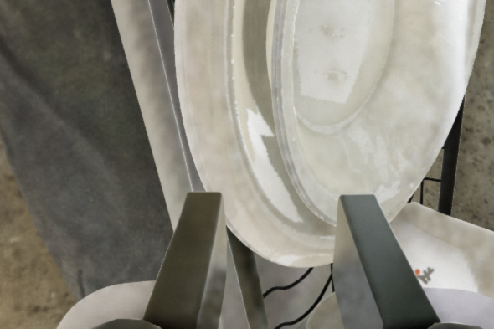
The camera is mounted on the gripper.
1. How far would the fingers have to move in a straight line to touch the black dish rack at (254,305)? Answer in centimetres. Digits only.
13.2
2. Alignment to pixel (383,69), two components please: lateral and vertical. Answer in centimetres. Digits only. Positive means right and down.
[6.7, -0.1]
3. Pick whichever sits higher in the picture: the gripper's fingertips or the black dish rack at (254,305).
the gripper's fingertips
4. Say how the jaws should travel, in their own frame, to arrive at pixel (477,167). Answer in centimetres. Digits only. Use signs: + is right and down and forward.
[19.3, 11.1, 28.5]
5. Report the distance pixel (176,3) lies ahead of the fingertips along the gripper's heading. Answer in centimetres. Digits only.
4.1
